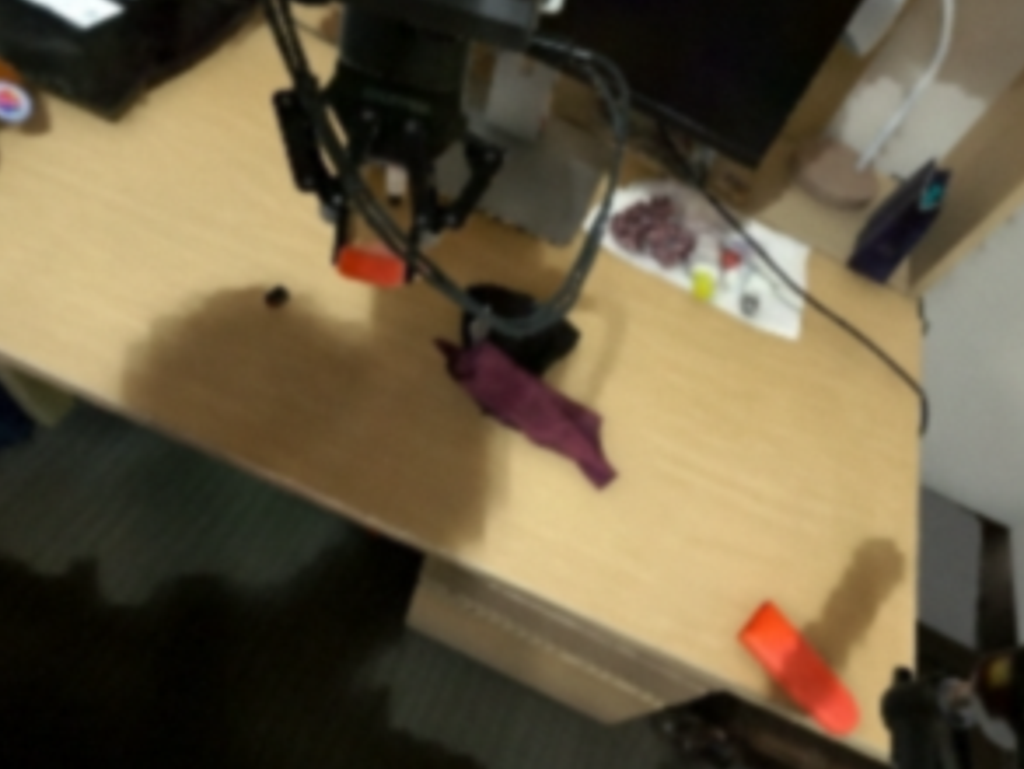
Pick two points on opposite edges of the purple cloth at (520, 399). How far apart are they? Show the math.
True size ≈ 19.0 cm
Edge pixels: (433, 340), (607, 458)
Apparent size = sqrt((607 - 433)^2 + (458 - 340)^2) = 210 px
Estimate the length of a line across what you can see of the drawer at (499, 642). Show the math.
True size ≈ 37.5 cm
Edge pixels: (412, 599), (639, 712)
Apparent size = sqrt((639 - 412)^2 + (712 - 599)^2) = 254 px
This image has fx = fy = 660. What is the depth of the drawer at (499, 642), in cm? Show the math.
Depth = focal length * true size / apparent size = 660 * 37.5 / 254 = 97.4 cm
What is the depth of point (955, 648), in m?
1.234
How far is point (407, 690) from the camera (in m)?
1.116
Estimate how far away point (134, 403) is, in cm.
50.5
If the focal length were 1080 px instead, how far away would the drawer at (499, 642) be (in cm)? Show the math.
Depth = focal length * true size / apparent size = 1080 * 37.5 / 254 = 159.4 cm
